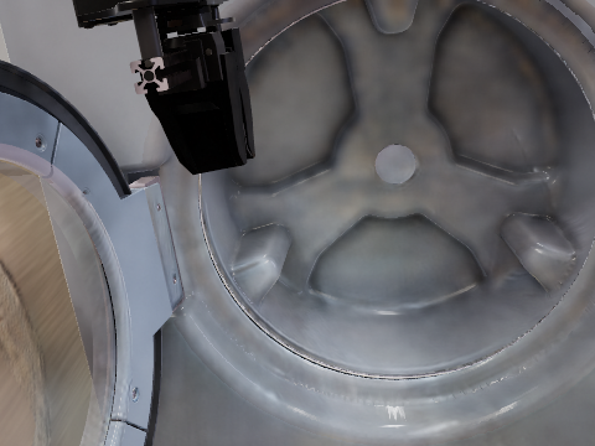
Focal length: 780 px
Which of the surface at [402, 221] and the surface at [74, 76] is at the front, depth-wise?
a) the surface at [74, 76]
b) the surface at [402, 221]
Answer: a)
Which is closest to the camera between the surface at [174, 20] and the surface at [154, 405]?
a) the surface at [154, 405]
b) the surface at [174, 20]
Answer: b)
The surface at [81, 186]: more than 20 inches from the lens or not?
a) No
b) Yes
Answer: a)
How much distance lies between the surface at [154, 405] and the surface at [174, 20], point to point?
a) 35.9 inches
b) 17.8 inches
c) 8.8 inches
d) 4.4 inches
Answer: c)
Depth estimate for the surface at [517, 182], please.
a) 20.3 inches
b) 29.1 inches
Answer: a)
